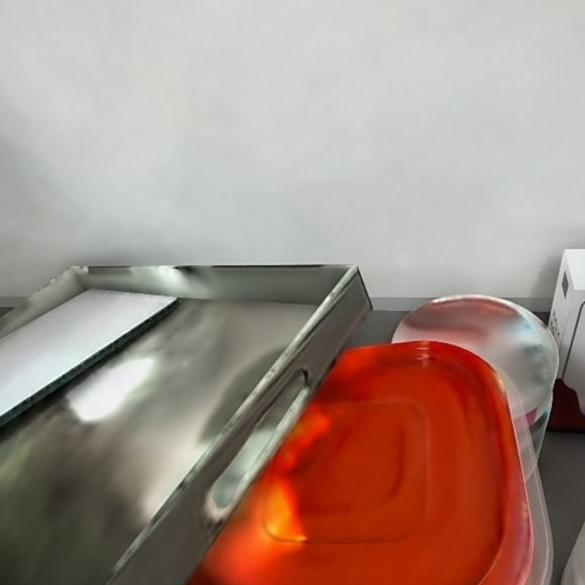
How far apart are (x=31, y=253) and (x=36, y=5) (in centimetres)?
25.3

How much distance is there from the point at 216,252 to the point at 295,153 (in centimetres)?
13.2

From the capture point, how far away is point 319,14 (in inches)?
12.05

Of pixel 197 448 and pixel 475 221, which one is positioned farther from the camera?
pixel 475 221

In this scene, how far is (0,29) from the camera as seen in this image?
1.195 ft

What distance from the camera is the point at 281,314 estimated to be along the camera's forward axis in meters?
0.329

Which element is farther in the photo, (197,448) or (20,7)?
(20,7)

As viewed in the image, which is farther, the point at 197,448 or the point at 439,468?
the point at 197,448

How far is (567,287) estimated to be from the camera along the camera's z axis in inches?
12.92

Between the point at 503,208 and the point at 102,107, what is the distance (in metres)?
0.317

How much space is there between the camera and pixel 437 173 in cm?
35.5

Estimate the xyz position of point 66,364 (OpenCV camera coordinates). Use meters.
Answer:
(-0.160, 0.052, 0.347)

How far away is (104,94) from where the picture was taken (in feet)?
1.240

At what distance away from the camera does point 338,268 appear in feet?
0.945

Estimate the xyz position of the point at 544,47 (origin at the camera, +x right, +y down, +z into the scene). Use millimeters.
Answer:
(150, -146, 287)

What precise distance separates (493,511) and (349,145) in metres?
0.264

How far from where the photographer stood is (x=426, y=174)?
0.357m

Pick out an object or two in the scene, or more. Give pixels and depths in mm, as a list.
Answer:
- flat white panel [80,341]: 379 mm
